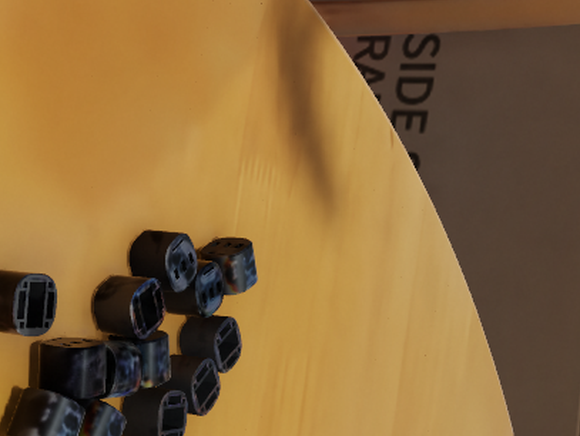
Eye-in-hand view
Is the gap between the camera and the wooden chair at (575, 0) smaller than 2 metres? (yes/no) Yes.
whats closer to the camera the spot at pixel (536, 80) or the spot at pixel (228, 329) The spot at pixel (228, 329).
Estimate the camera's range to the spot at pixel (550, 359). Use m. 1.55 metres.
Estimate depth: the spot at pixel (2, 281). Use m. 0.28 metres.
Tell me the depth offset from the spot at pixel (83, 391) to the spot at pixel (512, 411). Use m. 1.26 metres.
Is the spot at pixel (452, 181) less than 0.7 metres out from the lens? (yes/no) No.
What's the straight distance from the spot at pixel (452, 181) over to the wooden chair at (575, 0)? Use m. 0.65 metres.
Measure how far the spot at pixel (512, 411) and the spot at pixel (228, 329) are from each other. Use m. 1.25 metres.
